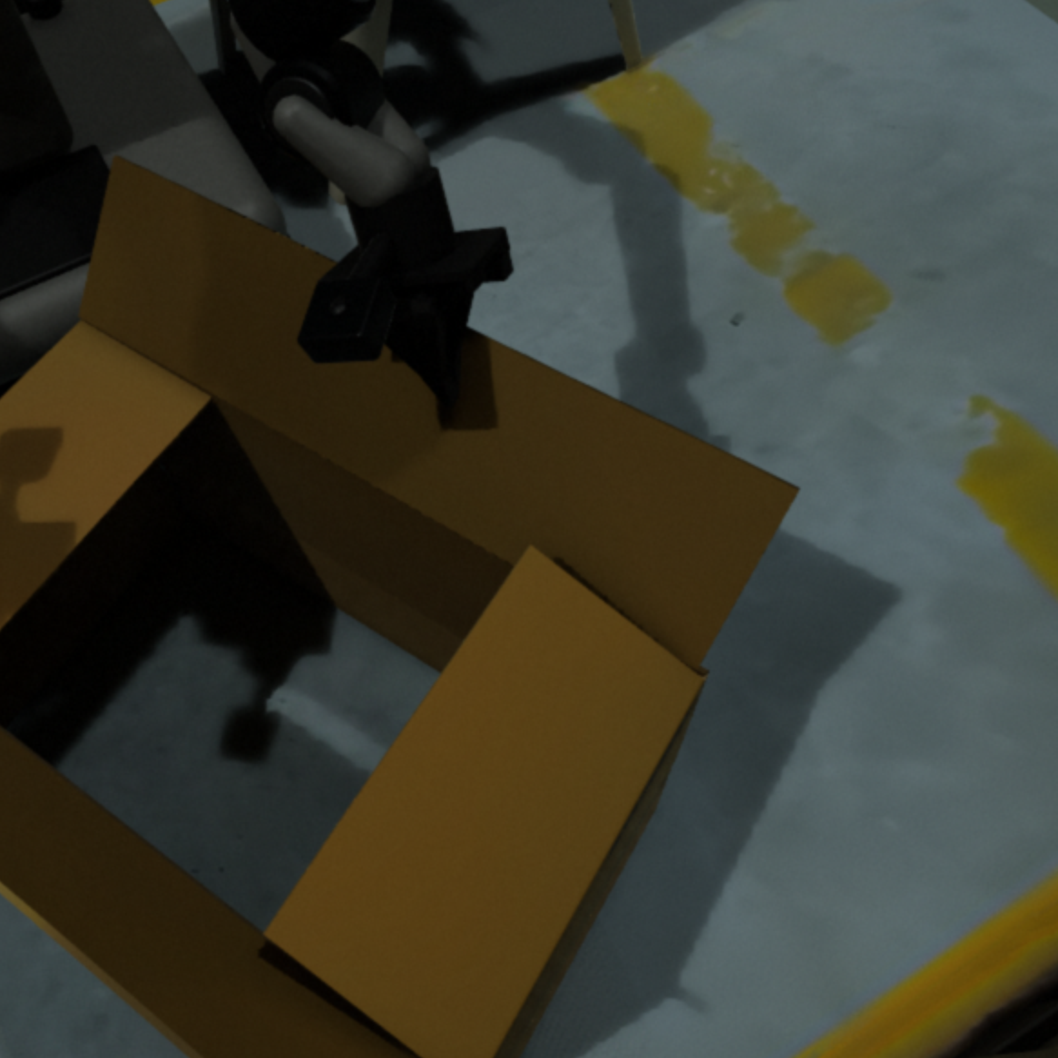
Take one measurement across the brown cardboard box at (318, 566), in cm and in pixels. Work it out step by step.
Real size ≈ 40.5 cm
Edge pixels: (20, 910), (509, 347)
Size in the image = √((509 − 20)² + (910 − 347)²) = 746 px
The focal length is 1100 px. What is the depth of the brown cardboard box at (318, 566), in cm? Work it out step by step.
Depth = focal length × real size / size in the image = 1100 × 40.5 / 746 = 59.7 cm
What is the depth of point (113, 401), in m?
0.814
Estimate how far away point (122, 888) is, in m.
0.568
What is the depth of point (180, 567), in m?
1.095
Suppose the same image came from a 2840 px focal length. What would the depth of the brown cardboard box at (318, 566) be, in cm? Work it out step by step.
Depth = focal length × real size / size in the image = 2840 × 40.5 / 746 = 154.2 cm
